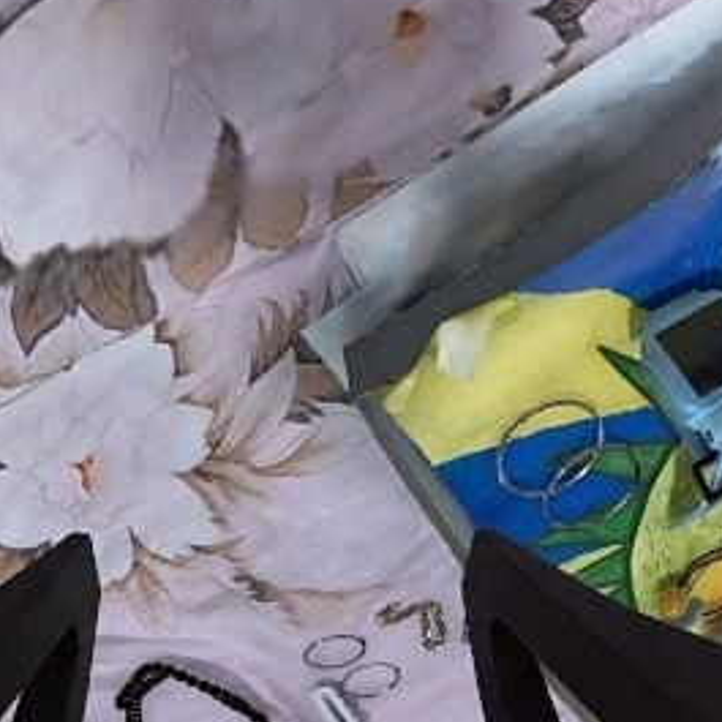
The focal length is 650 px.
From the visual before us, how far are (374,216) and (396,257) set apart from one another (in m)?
0.016

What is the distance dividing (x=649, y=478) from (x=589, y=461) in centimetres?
4.0

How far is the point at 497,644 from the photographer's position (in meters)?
0.092

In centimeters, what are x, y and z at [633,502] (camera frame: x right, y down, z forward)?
(12.5, 6.7, 27.8)

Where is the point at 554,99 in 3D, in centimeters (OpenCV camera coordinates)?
(6.7, -8.3, 19.8)

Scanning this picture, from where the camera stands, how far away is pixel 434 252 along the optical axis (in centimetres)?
21.7

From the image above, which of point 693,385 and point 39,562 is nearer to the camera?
point 39,562

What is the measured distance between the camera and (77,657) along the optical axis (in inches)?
3.25

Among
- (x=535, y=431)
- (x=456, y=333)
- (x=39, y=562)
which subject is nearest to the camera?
(x=39, y=562)

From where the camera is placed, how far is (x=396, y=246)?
0.214 meters

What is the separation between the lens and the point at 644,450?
10.40 inches

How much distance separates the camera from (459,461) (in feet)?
0.821

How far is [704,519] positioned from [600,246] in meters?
0.199

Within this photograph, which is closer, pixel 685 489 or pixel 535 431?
pixel 535 431

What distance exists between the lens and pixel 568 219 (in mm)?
204

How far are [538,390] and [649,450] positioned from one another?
0.070 metres

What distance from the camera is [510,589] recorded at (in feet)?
0.284
